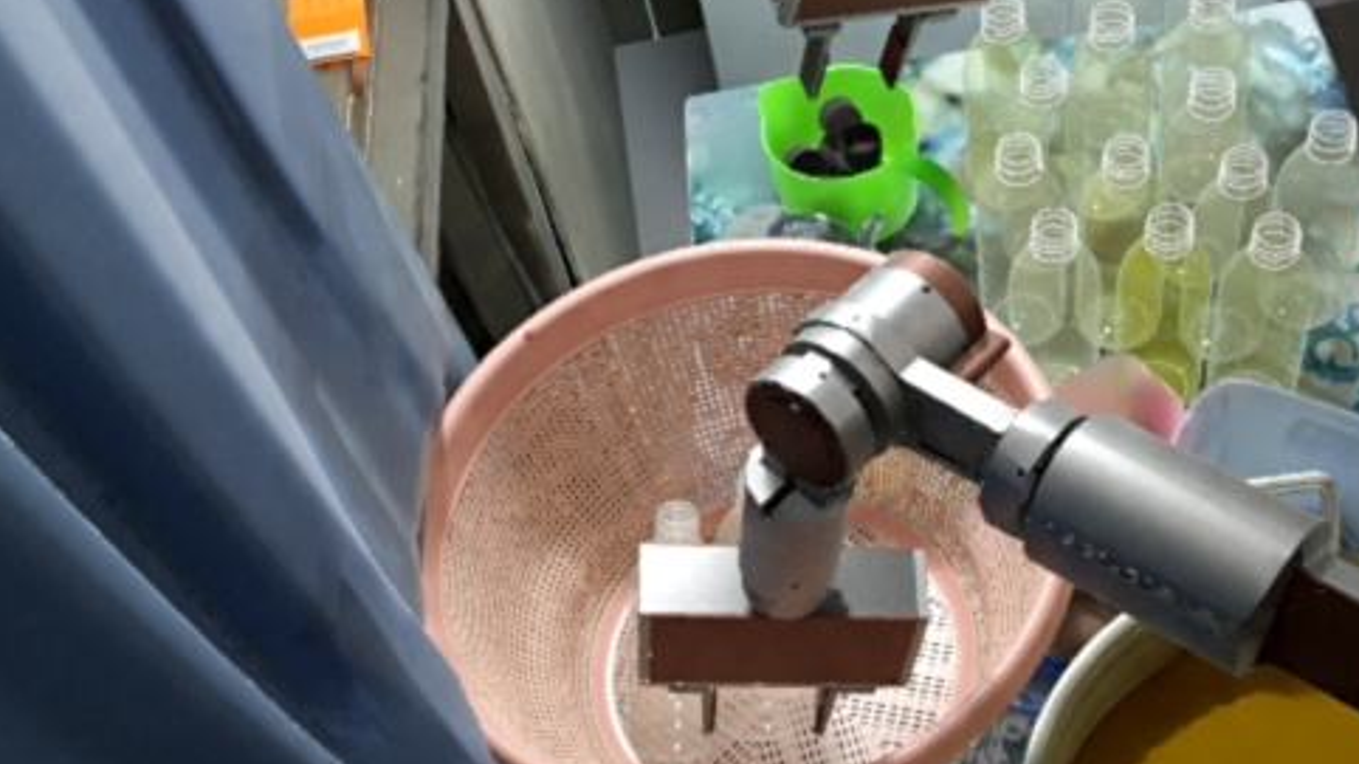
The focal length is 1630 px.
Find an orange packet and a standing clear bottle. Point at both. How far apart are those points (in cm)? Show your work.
Orange packet: at (322, 35), depth: about 105.0 cm
Standing clear bottle: at (1284, 300), depth: about 105.0 cm
Difference in the image plane: about 64.4 cm
Depth difference = 105.0 - 105.0 = 0.0 cm
Straight-line distance = sqrt(difference in the image plane^2 + depth difference^2) = sqrt(64.4^2 + 0.0^2) = 64.4 cm
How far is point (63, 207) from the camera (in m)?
0.473
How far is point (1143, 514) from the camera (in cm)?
64.9
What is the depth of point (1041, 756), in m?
0.867
